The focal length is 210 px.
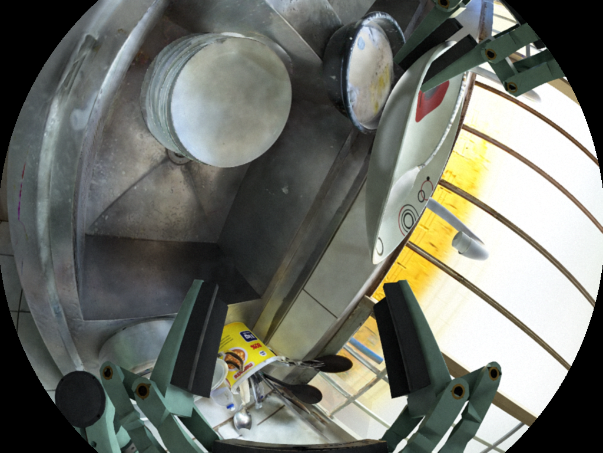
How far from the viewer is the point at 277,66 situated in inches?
13.81

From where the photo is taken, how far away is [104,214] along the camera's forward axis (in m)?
0.40

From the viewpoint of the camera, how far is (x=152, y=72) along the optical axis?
0.25 meters

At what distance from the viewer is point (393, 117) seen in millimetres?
85

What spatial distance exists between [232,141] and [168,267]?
0.38 m

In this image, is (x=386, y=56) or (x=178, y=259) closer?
(x=386, y=56)

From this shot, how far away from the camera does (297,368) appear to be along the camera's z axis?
1.934 feet

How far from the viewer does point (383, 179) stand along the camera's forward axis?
0.323 feet

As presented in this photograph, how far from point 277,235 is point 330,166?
0.24 m

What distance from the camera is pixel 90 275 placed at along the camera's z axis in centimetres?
29.2

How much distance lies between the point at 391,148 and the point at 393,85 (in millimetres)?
516

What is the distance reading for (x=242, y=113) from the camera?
1.238ft

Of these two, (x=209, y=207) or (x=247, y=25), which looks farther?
(x=209, y=207)

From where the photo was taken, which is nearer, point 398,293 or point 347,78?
point 398,293

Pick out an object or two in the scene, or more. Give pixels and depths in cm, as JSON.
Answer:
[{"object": "steel spoon", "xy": [246, 418], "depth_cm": 45.8}, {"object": "white plate", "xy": [215, 97], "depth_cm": 31.7}, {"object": "tap spout", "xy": [470, 249], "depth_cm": 18.4}, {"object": "clear bottle", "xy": [224, 396], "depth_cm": 43.5}]

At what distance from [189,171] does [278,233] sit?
1.100 feet

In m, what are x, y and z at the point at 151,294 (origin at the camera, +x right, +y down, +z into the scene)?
(-0.347, 0.156, 0.380)

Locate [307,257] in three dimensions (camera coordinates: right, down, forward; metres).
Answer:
(0.016, 0.087, 0.588)
